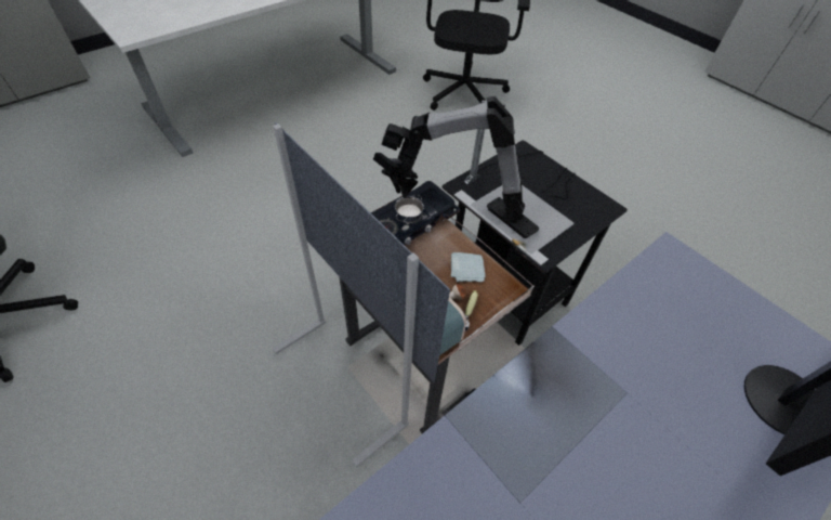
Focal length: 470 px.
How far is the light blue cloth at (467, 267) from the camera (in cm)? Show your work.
Actual span ≈ 10.6 cm
Opposite edges: (451, 267), (483, 267)
Span in the image = 483 − 451 = 32 px
Distance from the camera = focal length × actual span ÷ span in the image = 470 × 10.6 ÷ 32 = 155.7 cm
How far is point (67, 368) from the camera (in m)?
1.995
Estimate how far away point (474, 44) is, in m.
2.901
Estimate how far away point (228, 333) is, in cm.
213.0
